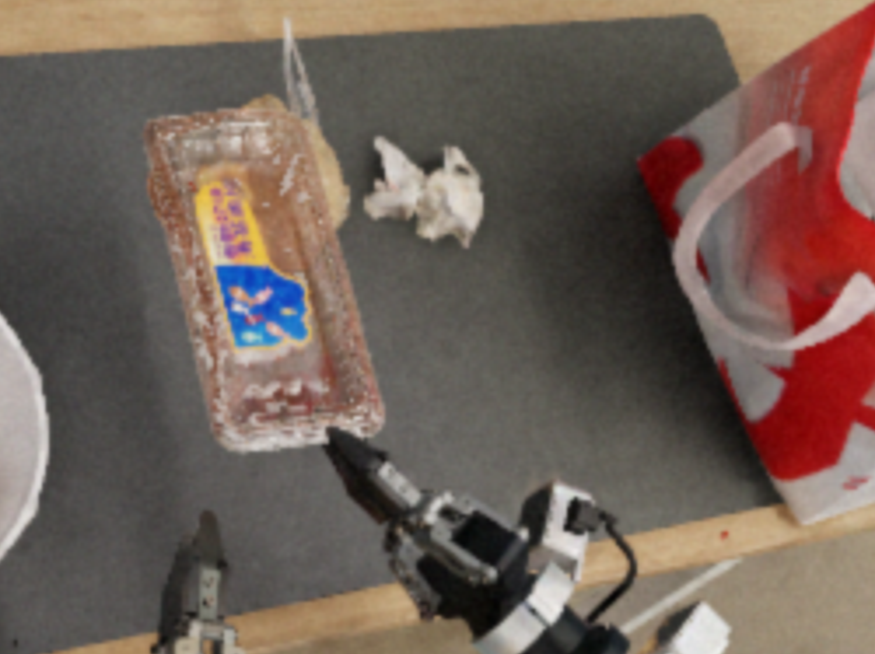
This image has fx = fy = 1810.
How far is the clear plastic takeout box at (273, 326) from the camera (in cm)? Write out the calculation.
True span ≈ 20.6 cm
Opposite edges: (216, 111), (304, 444)
Span in pixels = √((304 − 216)² + (444 − 111)²) = 344 px
Depth = focal length × true span ÷ span in pixels = 1810 × 20.6 ÷ 344 = 108.4 cm
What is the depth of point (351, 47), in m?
1.329
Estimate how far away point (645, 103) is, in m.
1.407
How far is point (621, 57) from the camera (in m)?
1.417
